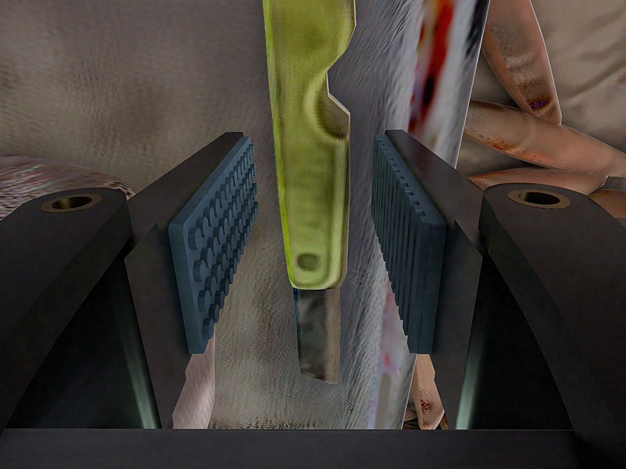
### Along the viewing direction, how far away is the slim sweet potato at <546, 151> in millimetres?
Around 212 mm.

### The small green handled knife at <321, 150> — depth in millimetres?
Around 114 mm.

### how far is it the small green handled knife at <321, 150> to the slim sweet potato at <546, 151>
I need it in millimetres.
Around 151 mm.

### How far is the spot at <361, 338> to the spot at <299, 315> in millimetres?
Around 36 mm.

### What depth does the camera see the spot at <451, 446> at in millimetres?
Around 24 mm.

